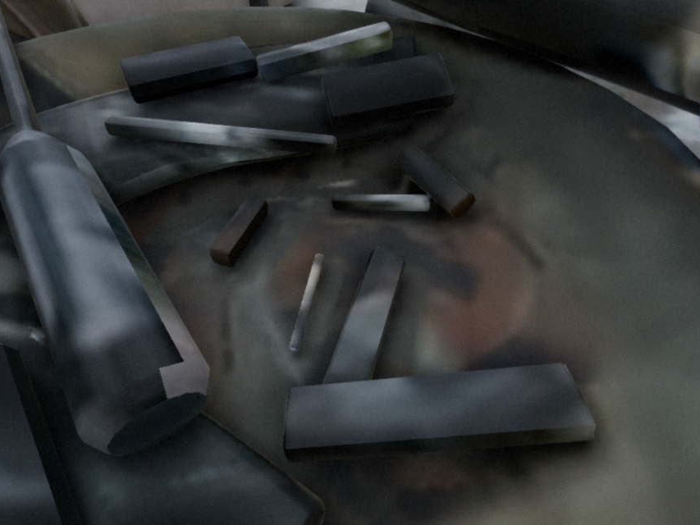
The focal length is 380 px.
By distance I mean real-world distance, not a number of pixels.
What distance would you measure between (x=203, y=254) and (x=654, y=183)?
94 mm

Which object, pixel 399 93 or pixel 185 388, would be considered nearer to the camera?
pixel 185 388

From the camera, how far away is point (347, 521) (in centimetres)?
5.8

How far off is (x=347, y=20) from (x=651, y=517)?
13.2cm

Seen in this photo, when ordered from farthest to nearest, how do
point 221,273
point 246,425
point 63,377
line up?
1. point 221,273
2. point 246,425
3. point 63,377

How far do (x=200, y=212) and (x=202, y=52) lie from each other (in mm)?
45

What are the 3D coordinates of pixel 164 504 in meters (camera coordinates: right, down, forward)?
(-0.023, 0.030, 0.046)

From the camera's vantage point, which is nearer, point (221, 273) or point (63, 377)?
point (63, 377)

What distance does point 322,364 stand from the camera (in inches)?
2.91

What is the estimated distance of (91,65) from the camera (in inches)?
4.27

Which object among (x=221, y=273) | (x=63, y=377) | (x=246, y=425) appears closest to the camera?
(x=63, y=377)

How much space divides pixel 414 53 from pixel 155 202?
0.272 feet

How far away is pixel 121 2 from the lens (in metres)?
0.145

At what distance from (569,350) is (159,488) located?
65 mm

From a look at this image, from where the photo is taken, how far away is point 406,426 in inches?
2.13

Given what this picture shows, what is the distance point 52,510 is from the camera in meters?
0.041

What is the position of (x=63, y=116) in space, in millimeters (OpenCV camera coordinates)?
(-72, -36, 93)

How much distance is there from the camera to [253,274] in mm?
87

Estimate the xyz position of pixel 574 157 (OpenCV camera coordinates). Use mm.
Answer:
(48, -22, 83)

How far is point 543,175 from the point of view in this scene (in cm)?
8.7

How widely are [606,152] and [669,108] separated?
0.305ft

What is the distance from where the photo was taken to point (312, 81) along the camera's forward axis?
10.9 cm

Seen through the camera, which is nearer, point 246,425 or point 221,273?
point 246,425
